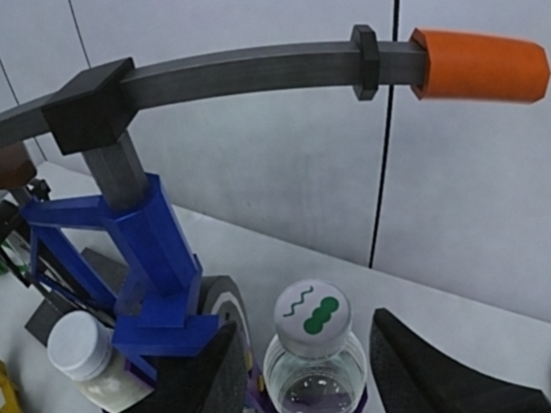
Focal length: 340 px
Which one is farther, camera-wise: the bike at pixel x=182, y=315 or the grip at pixel x=462, y=79? The bike is deeper.
In this picture, how far from the camera is the clear water bottle at pixel x=323, y=358, in centimeters? The clear water bottle at pixel x=323, y=358 sits about 12.5 cm away.
Can you tell how far the spot at x=538, y=78 is from the camera, in centimeters? 8.6 cm from the camera.
